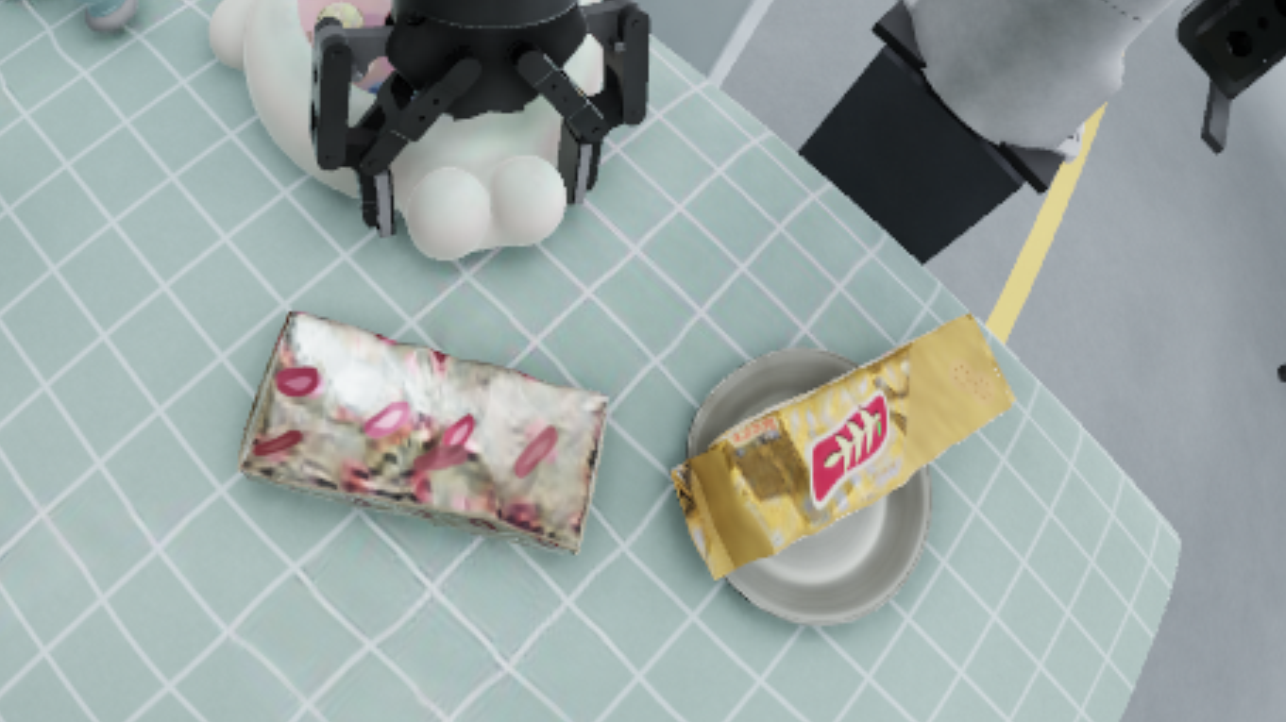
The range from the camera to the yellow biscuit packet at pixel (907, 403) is 0.372 metres.
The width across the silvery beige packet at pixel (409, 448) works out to 0.072 metres.
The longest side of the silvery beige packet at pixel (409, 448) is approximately 0.147 metres.
